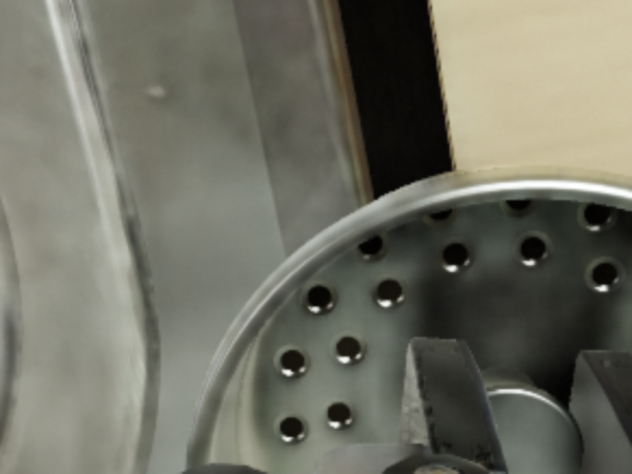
What's the range from the camera to point (626, 351) in cm? 17.3
Could you estimate how far point (187, 370) is from the camera in cm? 25.2
How far away does point (476, 435) sit from the point where this was shot in cm? 13.8
